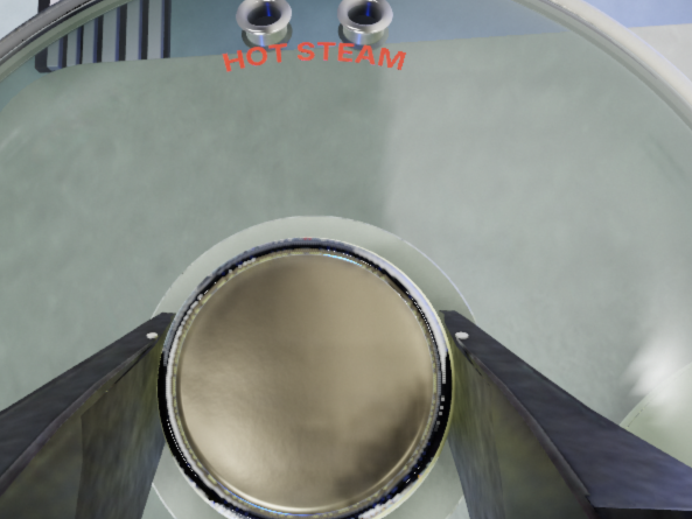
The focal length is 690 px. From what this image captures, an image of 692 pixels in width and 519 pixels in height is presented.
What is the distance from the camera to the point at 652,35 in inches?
13.37

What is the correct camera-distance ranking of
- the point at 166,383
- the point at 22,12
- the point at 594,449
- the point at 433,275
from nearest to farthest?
1. the point at 594,449
2. the point at 166,383
3. the point at 433,275
4. the point at 22,12

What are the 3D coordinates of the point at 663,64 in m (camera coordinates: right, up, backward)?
(0.081, 0.050, -0.176)

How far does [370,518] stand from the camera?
0.10m

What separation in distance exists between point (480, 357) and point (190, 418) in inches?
1.73

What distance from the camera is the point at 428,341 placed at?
10.4 centimetres

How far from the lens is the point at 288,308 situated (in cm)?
10.4

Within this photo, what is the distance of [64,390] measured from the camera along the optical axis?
92 millimetres

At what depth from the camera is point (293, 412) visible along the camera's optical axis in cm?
10.0

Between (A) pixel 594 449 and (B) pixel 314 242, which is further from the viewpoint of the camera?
(B) pixel 314 242

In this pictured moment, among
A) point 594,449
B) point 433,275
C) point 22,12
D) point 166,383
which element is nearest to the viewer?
point 594,449

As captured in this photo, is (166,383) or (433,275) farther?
(433,275)

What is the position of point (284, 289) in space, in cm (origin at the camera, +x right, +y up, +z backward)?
(-0.9, -0.5, -10.5)

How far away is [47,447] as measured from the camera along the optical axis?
7.8 centimetres

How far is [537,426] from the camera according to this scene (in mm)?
80

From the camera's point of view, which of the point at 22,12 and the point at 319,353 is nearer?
the point at 319,353

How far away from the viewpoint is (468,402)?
10.3 cm

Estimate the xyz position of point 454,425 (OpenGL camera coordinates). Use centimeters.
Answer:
(1.8, -2.7, -11.1)

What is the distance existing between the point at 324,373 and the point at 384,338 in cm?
1.0

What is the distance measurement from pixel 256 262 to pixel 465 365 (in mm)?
36

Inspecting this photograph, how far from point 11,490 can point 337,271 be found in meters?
0.05

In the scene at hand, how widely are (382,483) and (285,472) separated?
0.01m

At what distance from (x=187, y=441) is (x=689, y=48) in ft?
1.09
